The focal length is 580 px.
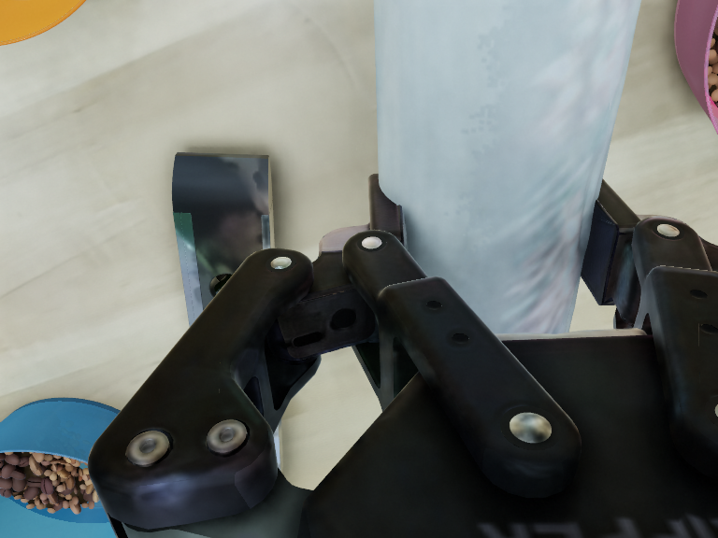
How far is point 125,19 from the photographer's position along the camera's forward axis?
225 millimetres

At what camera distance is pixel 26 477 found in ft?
1.154

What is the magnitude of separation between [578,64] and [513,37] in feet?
0.045

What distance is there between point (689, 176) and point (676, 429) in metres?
0.234

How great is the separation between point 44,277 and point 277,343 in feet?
0.721

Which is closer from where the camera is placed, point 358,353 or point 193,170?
point 358,353

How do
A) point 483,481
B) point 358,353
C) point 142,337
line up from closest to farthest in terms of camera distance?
1. point 483,481
2. point 358,353
3. point 142,337

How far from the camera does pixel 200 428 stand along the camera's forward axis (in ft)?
0.259

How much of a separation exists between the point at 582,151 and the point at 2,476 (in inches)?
14.42

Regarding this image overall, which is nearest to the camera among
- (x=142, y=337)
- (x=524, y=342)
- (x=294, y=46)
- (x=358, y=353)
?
(x=524, y=342)

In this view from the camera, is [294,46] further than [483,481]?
Yes

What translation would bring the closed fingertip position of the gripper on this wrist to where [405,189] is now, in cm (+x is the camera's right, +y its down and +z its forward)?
(-2.2, 0.2, -3.1)

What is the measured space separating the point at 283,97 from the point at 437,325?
0.180 metres

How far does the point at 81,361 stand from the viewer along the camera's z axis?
0.320m

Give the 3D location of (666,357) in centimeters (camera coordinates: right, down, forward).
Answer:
(4.4, 1.3, 8.3)

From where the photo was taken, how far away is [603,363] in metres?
0.089

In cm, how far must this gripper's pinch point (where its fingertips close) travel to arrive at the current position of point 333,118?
10.4

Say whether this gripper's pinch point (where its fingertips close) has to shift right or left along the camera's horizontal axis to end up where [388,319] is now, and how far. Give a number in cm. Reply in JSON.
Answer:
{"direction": "left", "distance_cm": 2.8}

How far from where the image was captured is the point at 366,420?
35.1 centimetres

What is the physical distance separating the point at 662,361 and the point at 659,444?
14mm

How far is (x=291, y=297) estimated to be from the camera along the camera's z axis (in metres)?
0.109

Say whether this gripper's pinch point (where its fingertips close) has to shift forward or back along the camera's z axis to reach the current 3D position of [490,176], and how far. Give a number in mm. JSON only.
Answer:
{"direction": "back", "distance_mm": 44}

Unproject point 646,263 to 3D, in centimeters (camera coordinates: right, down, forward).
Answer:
(5.4, -0.1, 10.9)

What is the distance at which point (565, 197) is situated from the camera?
12.5 centimetres

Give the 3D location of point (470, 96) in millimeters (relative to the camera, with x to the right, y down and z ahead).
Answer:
(22, -34, 114)

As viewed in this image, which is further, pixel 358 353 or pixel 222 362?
pixel 358 353

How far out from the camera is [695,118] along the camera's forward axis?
25.3 centimetres
